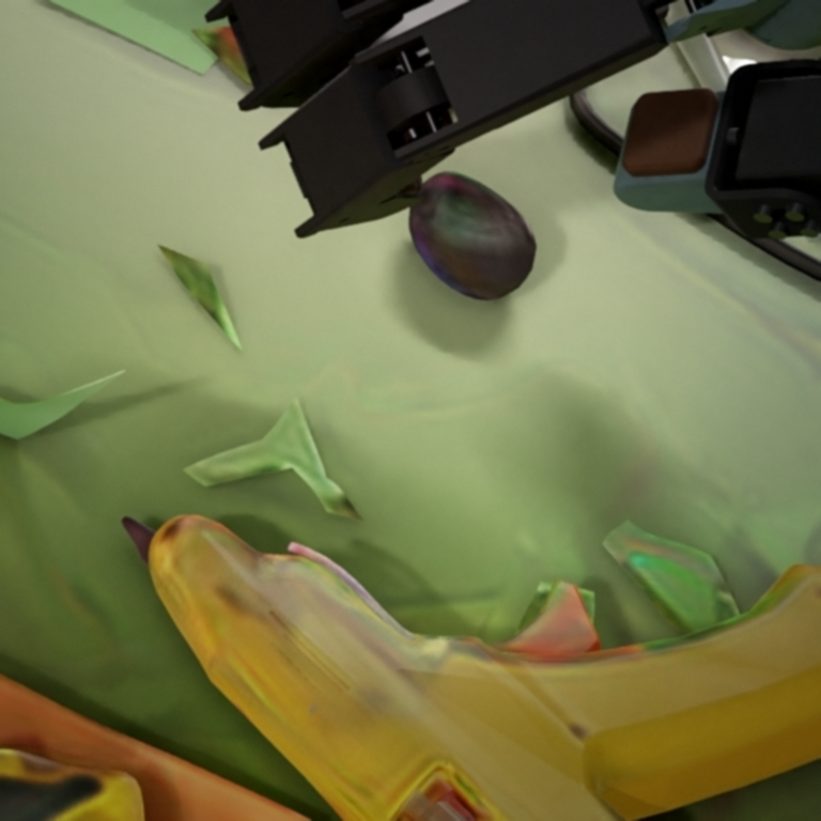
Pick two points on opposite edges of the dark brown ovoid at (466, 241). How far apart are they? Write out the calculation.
True size ≈ 2.2 cm
Opposite edges: (440, 279), (499, 195)
Size in pixels = √((499 − 440)² + (279 − 195)²) = 103 px
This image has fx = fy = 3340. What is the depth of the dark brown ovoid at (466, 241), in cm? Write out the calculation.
Depth = focal length × true size / size in pixels = 3340 × 2.2 / 103 = 71.3 cm
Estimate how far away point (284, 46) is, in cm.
61.9
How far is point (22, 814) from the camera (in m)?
0.564
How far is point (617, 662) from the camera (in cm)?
60.8
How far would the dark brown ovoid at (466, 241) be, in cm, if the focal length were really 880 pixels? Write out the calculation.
Depth = focal length × true size / size in pixels = 880 × 2.2 / 103 = 18.8 cm
